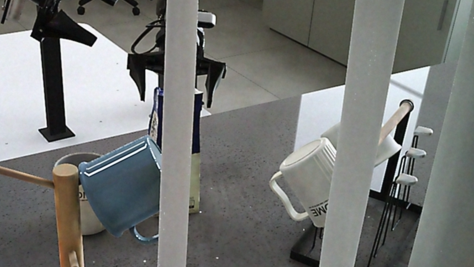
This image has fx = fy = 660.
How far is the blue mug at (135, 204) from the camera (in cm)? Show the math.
Real span ≈ 9.1 cm
Edge pixels: (113, 150), (152, 243)
Span in pixels = √((152 - 113)² + (243 - 150)²) = 101 px
Distance = focal length · real span / span in pixels = 660 · 9.1 / 101 = 59.5 cm
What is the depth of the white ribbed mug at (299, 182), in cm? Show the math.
Real span ≈ 10.9 cm
Edge pixels: (294, 220), (306, 143)
Span in pixels = √((306 - 294)² + (220 - 143)²) = 78 px
Distance = focal length · real span / span in pixels = 660 · 10.9 / 78 = 92.2 cm
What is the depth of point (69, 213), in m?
0.576
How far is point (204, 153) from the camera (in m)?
1.182
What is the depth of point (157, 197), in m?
0.559
